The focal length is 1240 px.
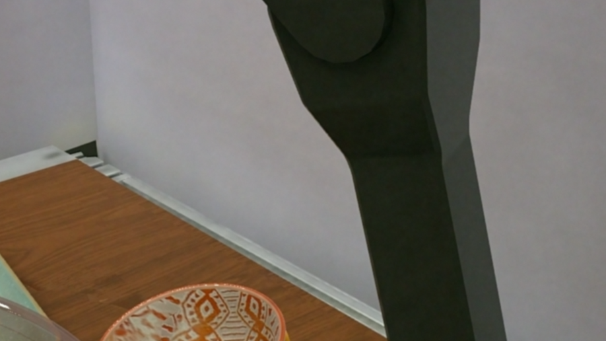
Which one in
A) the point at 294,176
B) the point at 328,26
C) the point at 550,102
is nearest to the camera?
the point at 328,26

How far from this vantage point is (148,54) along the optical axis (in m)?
1.187

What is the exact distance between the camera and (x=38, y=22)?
1.212m

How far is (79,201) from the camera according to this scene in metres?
1.132

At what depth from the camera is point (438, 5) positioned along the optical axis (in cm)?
41.3

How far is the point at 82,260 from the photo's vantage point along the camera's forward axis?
1.029m

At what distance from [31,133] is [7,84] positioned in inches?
2.37

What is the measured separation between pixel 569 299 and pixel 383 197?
1.482 ft

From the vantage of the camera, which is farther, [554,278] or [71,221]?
[71,221]

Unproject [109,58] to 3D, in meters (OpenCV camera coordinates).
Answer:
(-0.193, -0.112, 1.243)

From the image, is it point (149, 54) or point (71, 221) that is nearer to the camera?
point (71, 221)

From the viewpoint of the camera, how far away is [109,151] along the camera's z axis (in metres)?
1.293

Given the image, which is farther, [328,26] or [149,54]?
[149,54]

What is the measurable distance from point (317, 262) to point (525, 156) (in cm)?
27.0

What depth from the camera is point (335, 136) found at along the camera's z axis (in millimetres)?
440

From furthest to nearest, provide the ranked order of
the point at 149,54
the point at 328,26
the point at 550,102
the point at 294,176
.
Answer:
the point at 149,54, the point at 294,176, the point at 550,102, the point at 328,26

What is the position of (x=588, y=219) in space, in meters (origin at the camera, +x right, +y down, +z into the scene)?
(0.191, 0.032, 0.833)

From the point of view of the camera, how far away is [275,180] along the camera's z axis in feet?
3.567

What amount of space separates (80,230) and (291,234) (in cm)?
18.4

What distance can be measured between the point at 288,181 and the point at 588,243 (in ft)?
1.029

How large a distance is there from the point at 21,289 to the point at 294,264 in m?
0.260

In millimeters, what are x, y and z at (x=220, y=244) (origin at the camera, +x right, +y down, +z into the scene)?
(-71, 63, 1057)

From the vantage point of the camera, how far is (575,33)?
80.0 cm
